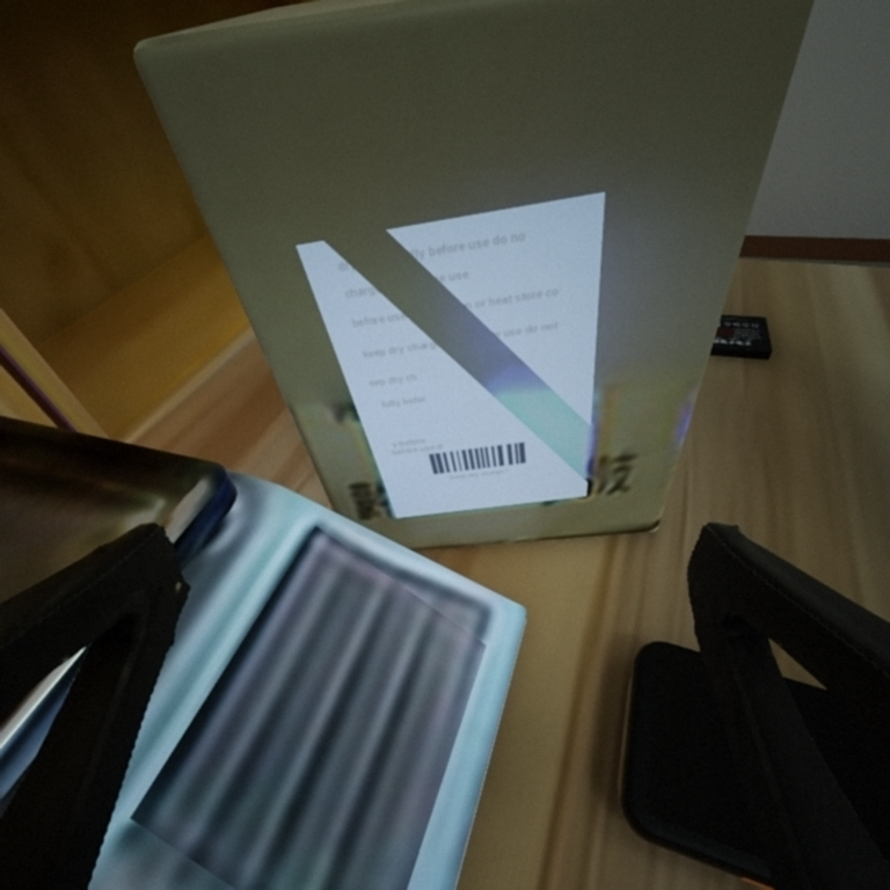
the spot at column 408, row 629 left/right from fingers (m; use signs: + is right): -0.013
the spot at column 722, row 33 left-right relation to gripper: right
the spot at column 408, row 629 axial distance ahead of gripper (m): 0.057
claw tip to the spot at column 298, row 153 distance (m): 0.133
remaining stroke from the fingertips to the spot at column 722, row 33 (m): 0.118
